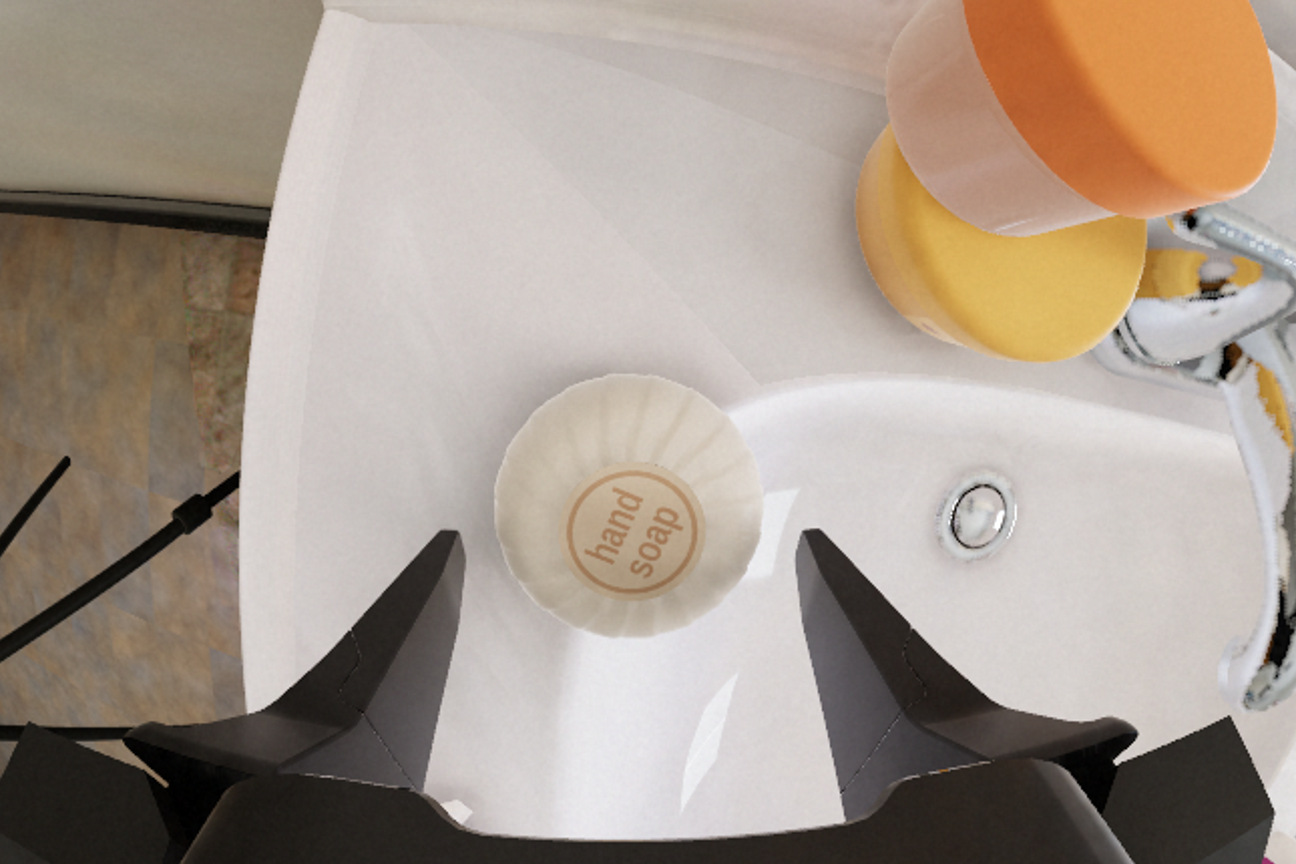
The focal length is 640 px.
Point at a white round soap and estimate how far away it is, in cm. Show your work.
Location: (635, 539)
Edges: (494, 506), (763, 506)
Span in pixels = 763 - 494 = 269 px
Physical span ≈ 5.6 cm
Depth = focal length × physical span / span in pixels = 640 × 5.6 / 269 = 13.3 cm
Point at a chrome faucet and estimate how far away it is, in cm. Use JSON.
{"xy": [1286, 631], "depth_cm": 9.5}
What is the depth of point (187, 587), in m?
1.037
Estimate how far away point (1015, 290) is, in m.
0.115
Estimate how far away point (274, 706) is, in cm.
8.0
